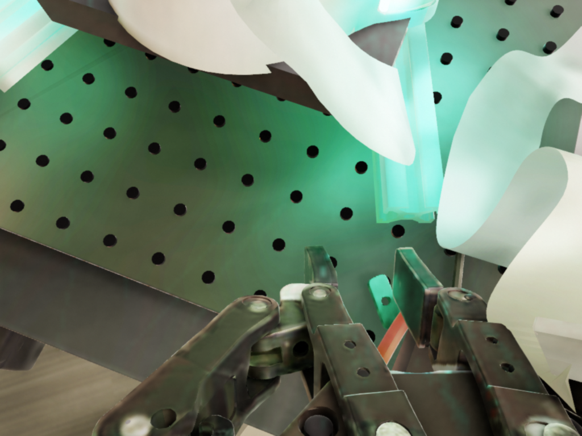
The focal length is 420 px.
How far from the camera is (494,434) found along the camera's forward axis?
0.077 m

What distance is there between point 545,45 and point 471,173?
10.6 cm

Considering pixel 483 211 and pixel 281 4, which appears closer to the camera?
pixel 281 4

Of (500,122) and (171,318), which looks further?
(171,318)

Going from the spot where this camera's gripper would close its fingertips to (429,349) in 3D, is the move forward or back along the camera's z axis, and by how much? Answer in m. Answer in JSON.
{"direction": "back", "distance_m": 0.040}

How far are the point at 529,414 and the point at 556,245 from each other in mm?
48

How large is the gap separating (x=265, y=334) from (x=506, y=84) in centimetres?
16.2

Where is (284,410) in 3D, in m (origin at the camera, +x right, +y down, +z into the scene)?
(-0.003, 0.087, 0.191)

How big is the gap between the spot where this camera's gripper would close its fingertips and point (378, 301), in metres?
0.022

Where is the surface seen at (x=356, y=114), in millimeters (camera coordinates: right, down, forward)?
(20, -32, 129)

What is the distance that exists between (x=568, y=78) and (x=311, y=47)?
131 millimetres

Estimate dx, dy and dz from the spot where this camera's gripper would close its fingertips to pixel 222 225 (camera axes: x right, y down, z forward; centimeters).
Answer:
(-6.0, -1.8, 2.7)

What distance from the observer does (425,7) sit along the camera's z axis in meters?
0.182

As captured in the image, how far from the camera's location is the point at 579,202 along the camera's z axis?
0.109 meters

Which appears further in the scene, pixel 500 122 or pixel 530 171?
pixel 500 122

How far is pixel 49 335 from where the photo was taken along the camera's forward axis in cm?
20.1

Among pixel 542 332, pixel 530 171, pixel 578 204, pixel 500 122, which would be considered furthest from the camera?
pixel 500 122

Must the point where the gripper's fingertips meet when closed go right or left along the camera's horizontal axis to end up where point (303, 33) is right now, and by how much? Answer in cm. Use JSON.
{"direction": "left", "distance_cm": 2.4}

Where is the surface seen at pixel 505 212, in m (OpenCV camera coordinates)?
(0.081, -0.002, 0.160)

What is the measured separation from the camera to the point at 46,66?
22.7 cm

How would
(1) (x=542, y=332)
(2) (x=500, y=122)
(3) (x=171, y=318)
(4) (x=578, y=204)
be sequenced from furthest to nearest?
(3) (x=171, y=318), (2) (x=500, y=122), (4) (x=578, y=204), (1) (x=542, y=332)

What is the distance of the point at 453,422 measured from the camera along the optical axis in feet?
0.274

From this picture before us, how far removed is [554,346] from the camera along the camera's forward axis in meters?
0.078

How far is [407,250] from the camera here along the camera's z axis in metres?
0.163

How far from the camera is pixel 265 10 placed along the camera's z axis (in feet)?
0.366

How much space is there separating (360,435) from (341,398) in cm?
1.2

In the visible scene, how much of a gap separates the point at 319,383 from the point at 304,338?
0.063 feet
